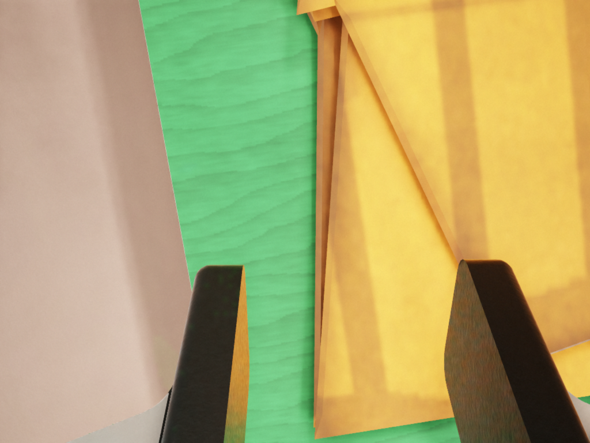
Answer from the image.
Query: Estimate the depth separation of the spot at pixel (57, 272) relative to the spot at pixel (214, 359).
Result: about 15.3 centimetres
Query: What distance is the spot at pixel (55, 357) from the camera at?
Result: about 23.0 centimetres
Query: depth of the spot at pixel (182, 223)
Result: about 14.9 centimetres
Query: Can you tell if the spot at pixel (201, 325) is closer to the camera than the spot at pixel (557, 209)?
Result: yes
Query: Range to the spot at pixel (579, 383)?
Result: about 14.6 centimetres
